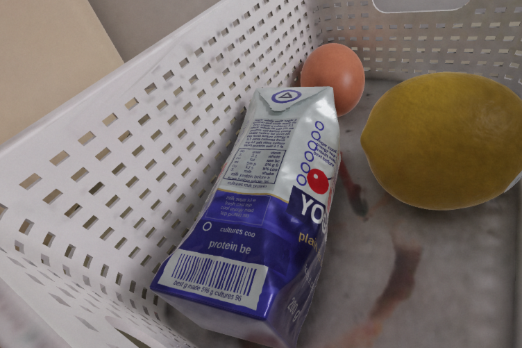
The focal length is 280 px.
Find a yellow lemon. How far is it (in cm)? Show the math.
Pixel: (423, 165)
Edges: (424, 74), (476, 204)
Size in the image = sqrt((476 - 424)^2 + (204 - 74)^2) = 140 px
True size ≈ 5.3 cm
Distance = focal length * true size / size in the image = 280 * 5.3 / 140 = 10.6 cm
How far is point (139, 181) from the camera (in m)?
0.109
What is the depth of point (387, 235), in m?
0.127
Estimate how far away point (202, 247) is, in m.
0.088
